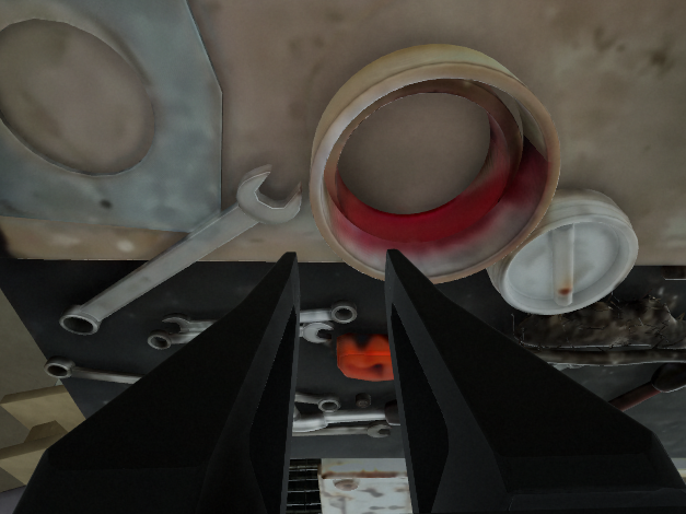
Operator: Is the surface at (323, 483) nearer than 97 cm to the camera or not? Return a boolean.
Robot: true
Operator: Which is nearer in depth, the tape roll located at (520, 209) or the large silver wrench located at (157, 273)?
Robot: tape roll
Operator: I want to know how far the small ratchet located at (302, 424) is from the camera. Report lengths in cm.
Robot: 32.9
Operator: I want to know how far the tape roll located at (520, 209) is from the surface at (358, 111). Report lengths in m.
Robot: 0.074
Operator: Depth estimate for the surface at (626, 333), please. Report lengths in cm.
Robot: 25.9
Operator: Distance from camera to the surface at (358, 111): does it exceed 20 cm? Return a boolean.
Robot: false
